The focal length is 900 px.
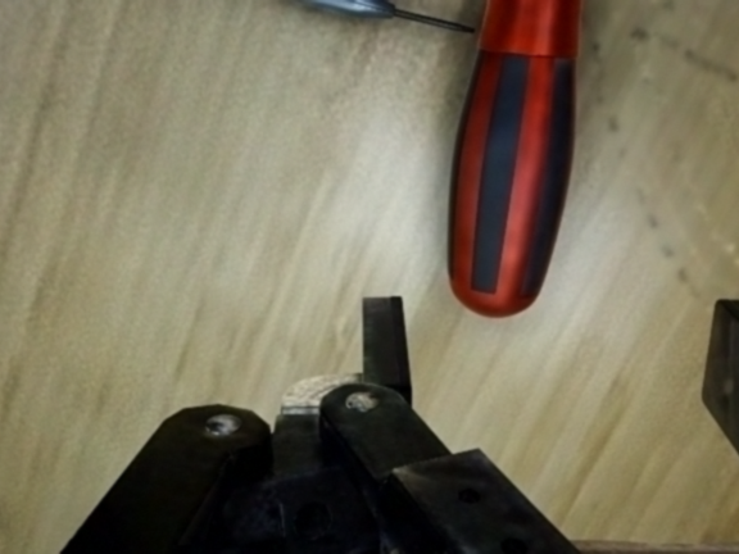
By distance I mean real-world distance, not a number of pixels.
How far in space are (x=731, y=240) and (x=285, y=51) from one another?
143 millimetres

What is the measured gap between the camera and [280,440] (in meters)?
0.124

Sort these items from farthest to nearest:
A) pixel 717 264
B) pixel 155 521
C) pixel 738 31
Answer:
1. pixel 717 264
2. pixel 738 31
3. pixel 155 521

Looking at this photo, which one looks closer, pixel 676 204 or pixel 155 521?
pixel 155 521

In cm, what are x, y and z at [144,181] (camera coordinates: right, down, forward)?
(-6.6, -2.8, 26.3)

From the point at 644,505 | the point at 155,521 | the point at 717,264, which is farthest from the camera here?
the point at 644,505

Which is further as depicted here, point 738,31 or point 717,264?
point 717,264

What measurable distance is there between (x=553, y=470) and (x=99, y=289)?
15.6 cm

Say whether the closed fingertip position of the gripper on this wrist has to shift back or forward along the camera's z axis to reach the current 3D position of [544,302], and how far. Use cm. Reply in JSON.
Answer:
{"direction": "forward", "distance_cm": 10.5}

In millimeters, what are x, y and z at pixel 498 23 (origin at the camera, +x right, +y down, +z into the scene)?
(32, -64, 226)

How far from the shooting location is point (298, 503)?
118 mm

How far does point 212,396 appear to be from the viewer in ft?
0.940

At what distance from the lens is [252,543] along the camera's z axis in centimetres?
11.7

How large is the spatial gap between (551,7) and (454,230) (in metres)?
0.062

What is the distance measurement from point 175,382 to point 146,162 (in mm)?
71

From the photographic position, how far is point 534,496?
0.300 metres

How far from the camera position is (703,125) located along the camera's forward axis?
0.850 ft

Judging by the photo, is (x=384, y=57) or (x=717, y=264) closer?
(x=384, y=57)

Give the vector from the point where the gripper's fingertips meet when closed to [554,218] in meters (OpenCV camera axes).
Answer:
(0.015, -0.028, 0.067)

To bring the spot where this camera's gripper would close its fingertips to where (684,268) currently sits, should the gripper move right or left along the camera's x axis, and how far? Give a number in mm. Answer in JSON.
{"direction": "right", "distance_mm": 61}

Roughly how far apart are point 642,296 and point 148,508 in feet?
0.683

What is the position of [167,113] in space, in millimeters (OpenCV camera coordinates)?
(-57, -47, 256)

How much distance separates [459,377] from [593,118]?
89 millimetres

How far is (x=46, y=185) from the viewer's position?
263 mm

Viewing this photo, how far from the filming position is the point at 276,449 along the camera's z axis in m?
0.122

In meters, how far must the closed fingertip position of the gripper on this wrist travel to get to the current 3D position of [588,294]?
0.109

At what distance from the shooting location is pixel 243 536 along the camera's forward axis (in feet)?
0.383
